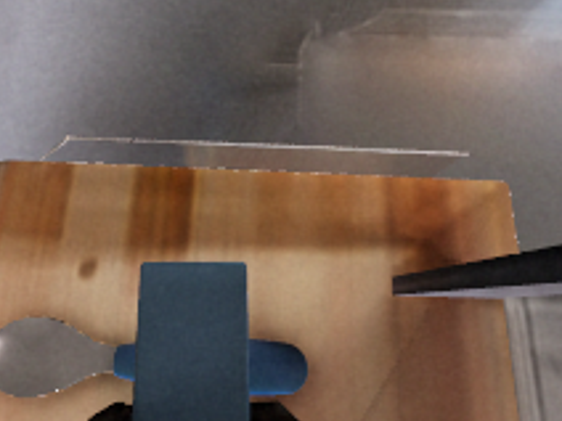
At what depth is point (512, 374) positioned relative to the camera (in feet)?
0.62

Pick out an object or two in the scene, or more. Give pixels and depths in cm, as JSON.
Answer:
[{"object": "spoon", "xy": [17, 350], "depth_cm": 15.2}]

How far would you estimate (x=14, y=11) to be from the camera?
806 mm

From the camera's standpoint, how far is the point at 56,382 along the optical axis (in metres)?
0.15

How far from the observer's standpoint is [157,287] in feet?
0.34

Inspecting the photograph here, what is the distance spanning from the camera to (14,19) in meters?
0.80
